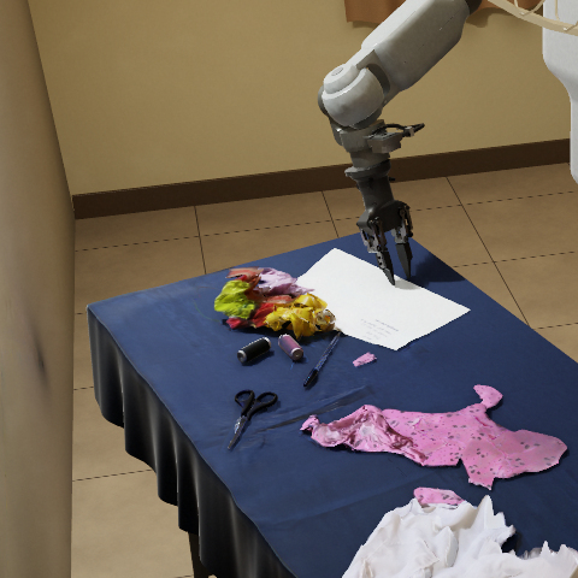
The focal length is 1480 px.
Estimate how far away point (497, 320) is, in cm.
231.4
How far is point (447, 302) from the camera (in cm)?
237.0
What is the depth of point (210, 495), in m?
2.006
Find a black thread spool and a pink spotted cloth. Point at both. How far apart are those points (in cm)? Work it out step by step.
Black thread spool: pixel (263, 347), depth ≈ 224.3 cm
Pink spotted cloth: pixel (448, 441), depth ≈ 201.2 cm
Gap in the image plane ≈ 29.5 cm
Depth gap = 224.3 − 201.2 = 23.1 cm
Total distance = √(gap in the image plane² + depth gap²) = √(29.5² + 23.1²) = 37.5 cm
